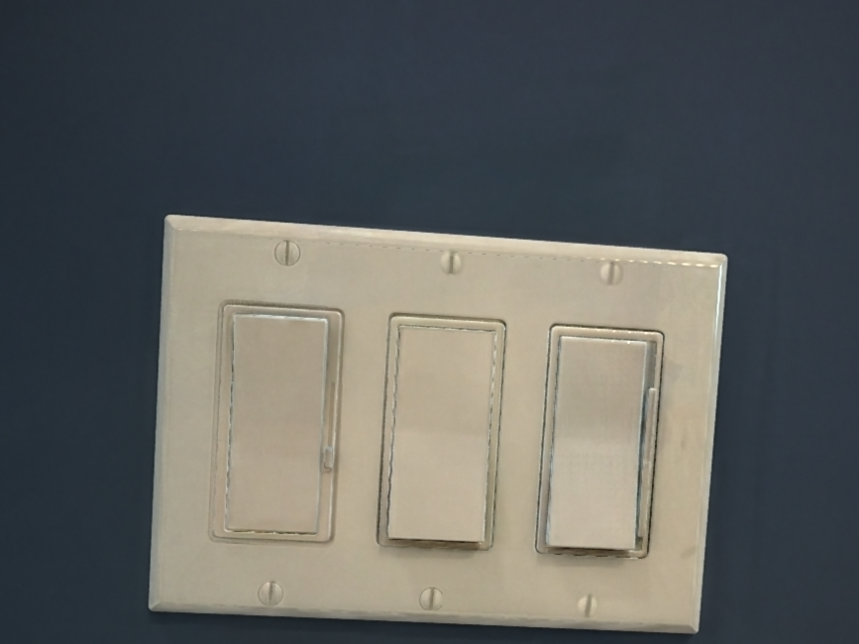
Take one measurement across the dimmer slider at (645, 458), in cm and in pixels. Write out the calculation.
Physical size ≈ 4.3 cm
Edge pixels: (640, 536), (651, 388)
Size in pixels = sqrt((651 - 640)^2 + (536 - 388)^2) = 148 px
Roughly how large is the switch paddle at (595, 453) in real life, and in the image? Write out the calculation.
Physical size ≈ 6.0 cm
Edge pixels: (590, 547), (602, 338)
Size in pixels = sqrt((602 - 590)^2 + (547 - 338)^2) = 209 px
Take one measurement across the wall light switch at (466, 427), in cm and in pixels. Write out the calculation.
Physical size ≈ 16.0 cm
Edge pixels: (156, 412), (713, 440)
Size in pixels = sqrt((713 - 156)^2 + (440 - 412)^2) = 558 px
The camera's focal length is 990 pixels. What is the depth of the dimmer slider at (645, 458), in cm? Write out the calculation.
Depth = focal length * physical size / size in pixels = 990 * 4.3 / 148 = 28.8 cm
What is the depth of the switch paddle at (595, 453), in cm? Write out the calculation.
Depth = focal length * physical size / size in pixels = 990 * 6.0 / 209 = 28.4 cm
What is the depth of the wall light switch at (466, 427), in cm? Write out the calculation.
Depth = focal length * physical size / size in pixels = 990 * 16.0 / 558 = 28.4 cm
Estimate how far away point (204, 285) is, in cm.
27.6
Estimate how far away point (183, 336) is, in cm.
27.6
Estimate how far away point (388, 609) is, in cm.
28.6
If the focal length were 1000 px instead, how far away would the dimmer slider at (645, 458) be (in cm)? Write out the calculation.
Depth = focal length * physical size / size in pixels = 1000 * 4.3 / 148 = 29.1 cm
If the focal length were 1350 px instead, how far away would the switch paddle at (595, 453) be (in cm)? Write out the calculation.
Depth = focal length * physical size / size in pixels = 1350 * 6.0 / 209 = 38.8 cm
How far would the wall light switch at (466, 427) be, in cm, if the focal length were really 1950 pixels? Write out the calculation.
Depth = focal length * physical size / size in pixels = 1950 * 16.0 / 558 = 55.9 cm
